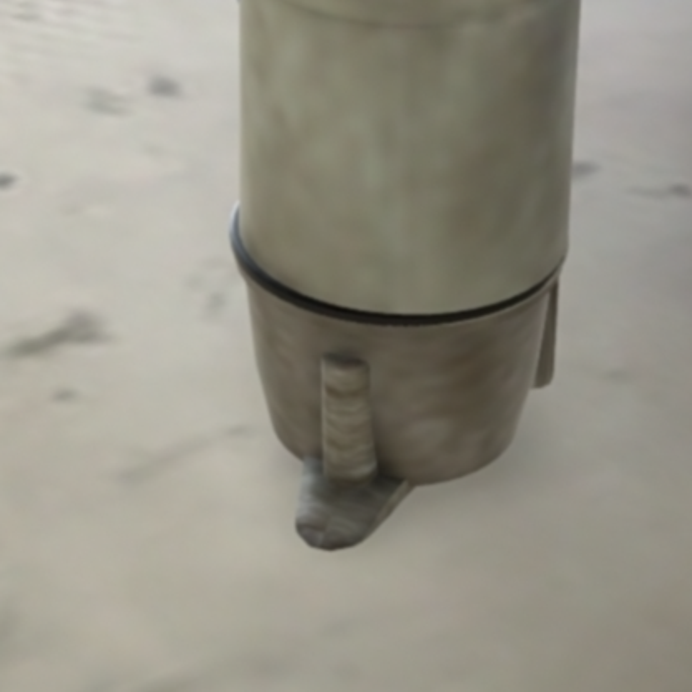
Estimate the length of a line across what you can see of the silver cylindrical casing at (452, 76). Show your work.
Actual span: about 5.7 cm
Endpoints: (239, 66), (575, 83)
Span in pixels = sqrt((575 - 239)^2 + (83 - 66)^2) = 336 px
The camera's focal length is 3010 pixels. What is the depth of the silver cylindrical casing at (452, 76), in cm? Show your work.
Depth = focal length * actual span / span in pixels = 3010 * 5.7 / 336 = 51.1 cm
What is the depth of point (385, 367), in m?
0.52
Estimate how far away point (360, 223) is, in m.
0.51
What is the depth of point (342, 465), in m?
0.54
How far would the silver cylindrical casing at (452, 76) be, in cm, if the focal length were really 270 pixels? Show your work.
Depth = focal length * actual span / span in pixels = 270 * 5.7 / 336 = 4.6 cm
